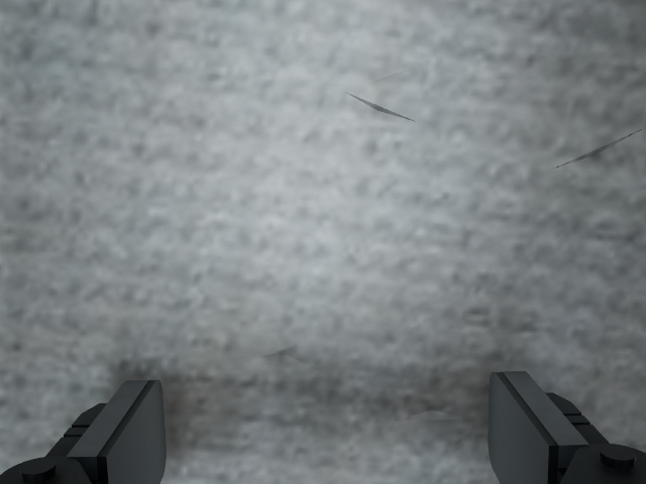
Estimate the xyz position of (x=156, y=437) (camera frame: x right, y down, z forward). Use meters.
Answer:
(-0.035, 0.041, 0.141)

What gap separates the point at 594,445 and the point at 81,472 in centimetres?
8.0

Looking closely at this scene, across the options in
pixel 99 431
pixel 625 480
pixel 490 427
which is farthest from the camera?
pixel 490 427

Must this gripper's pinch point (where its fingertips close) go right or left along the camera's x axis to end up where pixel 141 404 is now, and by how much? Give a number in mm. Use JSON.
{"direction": "left", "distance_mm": 36}

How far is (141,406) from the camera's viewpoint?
131mm

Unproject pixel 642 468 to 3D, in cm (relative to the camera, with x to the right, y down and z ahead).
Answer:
(4.7, 3.3, 10.0)

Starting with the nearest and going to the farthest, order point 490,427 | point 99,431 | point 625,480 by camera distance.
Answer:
point 625,480 < point 99,431 < point 490,427

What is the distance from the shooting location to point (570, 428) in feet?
0.380

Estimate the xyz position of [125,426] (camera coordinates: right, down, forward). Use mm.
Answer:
(-35, 33, 120)

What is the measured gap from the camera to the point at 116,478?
4.50 inches

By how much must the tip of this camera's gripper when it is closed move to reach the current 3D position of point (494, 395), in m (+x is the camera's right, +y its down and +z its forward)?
(0.035, -0.006, -0.006)

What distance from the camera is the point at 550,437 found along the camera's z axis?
113mm

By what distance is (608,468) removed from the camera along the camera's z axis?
0.329 feet

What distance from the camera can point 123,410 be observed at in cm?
12.7

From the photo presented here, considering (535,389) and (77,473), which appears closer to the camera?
(77,473)

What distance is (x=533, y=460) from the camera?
11.8cm

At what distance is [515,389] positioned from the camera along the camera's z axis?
0.133m

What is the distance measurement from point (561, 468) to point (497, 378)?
32 mm

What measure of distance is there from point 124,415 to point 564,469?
0.077 m

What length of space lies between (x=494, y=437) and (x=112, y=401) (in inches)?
3.11

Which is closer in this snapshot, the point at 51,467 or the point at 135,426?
the point at 51,467

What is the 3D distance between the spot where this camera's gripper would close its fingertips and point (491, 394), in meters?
0.036

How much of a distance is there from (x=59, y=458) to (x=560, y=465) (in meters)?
0.080

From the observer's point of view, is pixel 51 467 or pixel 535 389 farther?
pixel 535 389

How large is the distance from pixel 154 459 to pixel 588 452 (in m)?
0.084

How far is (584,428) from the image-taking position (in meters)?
0.125
